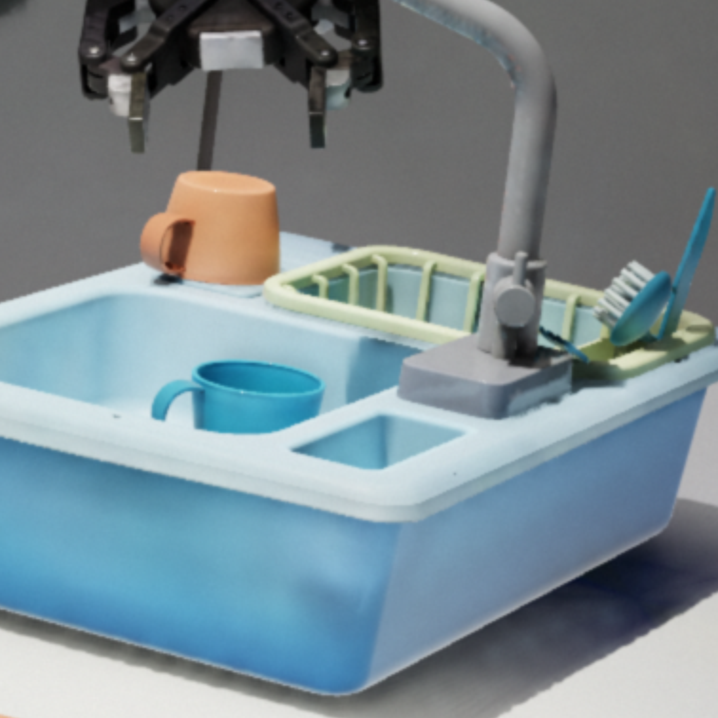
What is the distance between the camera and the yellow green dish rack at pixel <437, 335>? 1.91m
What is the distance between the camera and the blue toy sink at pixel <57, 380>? 1.92m
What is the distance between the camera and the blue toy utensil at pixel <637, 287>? 1.93m
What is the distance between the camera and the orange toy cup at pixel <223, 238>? 1.97m
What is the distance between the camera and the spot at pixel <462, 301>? 2.05m
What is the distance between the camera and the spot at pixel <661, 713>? 1.76m
